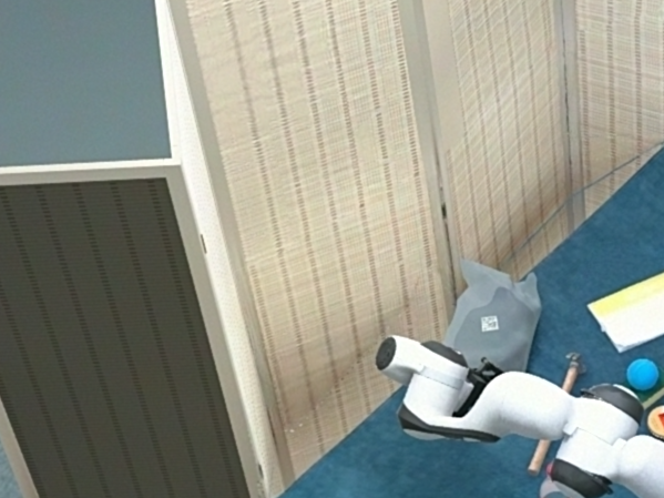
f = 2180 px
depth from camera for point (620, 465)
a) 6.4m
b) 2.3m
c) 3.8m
c
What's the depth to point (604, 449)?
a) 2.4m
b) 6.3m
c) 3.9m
c
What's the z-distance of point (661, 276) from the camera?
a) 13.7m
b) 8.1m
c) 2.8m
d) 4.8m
d
